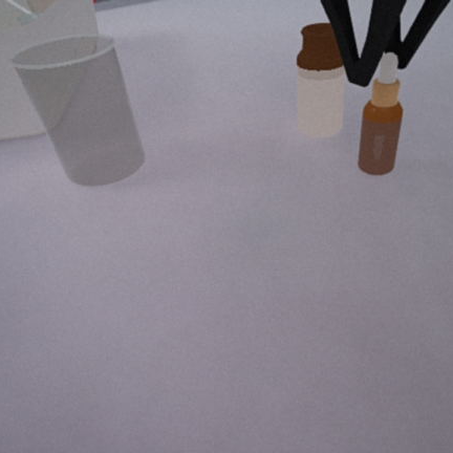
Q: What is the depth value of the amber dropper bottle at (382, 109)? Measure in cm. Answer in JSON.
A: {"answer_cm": 27.4}
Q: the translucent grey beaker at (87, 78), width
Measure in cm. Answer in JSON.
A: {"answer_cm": 6.4}
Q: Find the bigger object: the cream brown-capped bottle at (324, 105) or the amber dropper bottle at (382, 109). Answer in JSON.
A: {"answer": "amber dropper bottle"}
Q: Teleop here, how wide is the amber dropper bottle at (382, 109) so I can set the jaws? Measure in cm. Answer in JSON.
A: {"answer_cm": 2.7}
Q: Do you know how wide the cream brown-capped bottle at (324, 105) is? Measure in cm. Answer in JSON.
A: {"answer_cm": 4.0}
